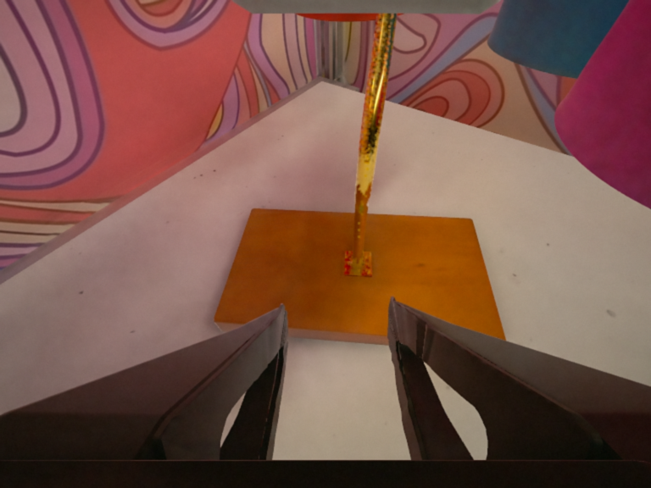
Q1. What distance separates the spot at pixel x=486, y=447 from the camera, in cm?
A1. 18.8 cm

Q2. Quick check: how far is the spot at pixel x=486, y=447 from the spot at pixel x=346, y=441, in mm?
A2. 88 mm

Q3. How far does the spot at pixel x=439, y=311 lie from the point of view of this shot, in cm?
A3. 22.1 cm

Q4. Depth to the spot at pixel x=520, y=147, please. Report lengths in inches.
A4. 14.8 in

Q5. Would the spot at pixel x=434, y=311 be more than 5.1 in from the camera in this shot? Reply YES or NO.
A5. YES

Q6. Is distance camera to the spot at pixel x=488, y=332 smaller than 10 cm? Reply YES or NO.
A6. NO

